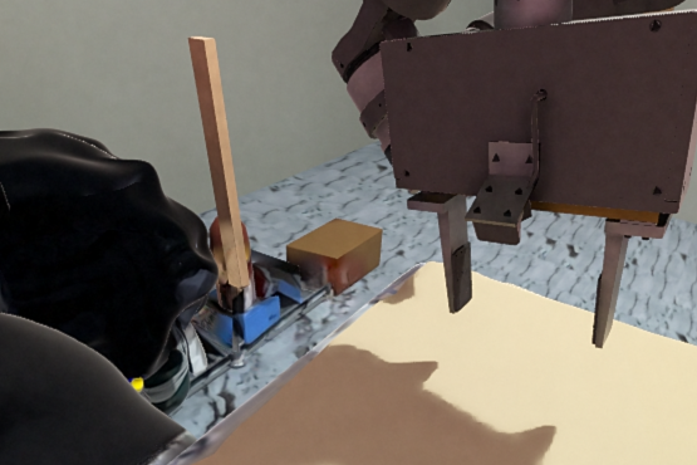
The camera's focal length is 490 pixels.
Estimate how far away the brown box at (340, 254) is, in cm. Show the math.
Physical size ≈ 24.9 cm
Endpoints: (323, 224), (356, 282)
Size in the image = √((356 − 323)² + (282 − 224)²) = 67 px
Distance = focal length × physical size / size in the image = 490 × 24.9 / 67 = 182.1 cm
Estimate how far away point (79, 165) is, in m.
0.897
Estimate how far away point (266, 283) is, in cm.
152.6
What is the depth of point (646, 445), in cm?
31.9
